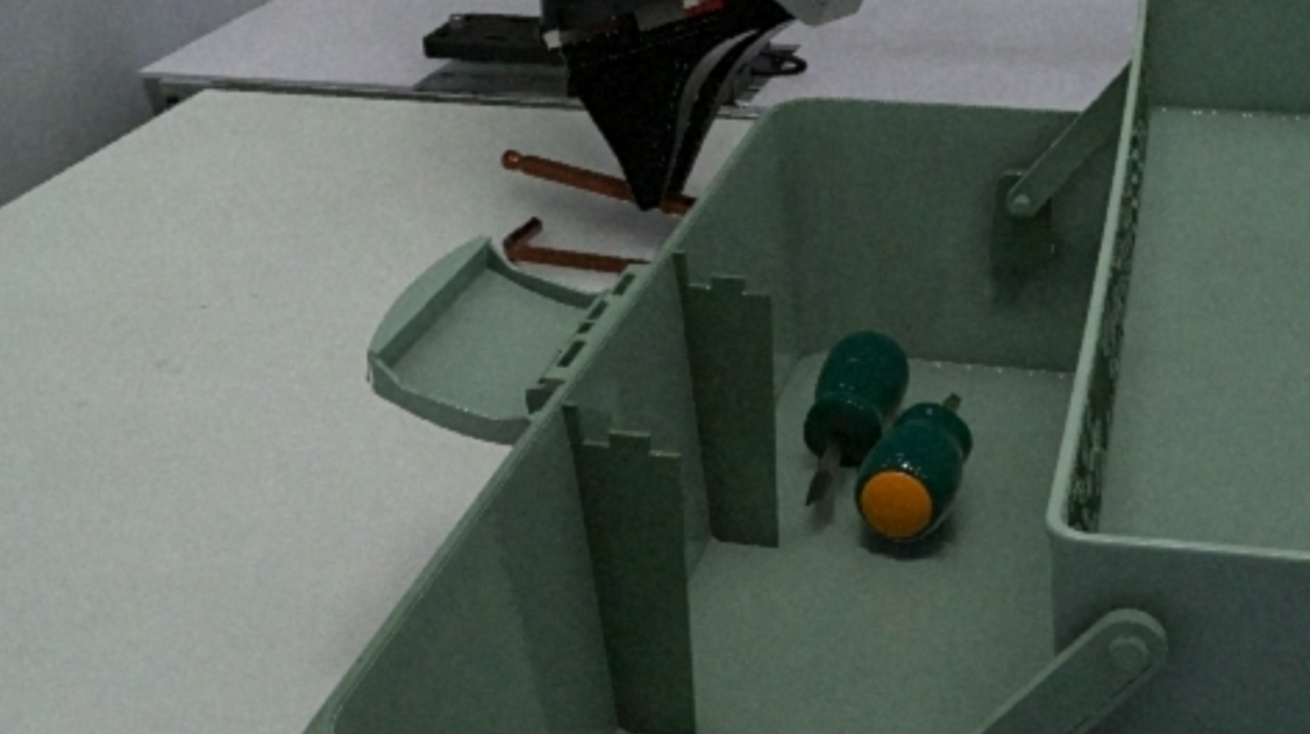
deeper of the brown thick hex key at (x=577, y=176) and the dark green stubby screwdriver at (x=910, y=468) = brown thick hex key
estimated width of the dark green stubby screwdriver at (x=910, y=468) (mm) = 30
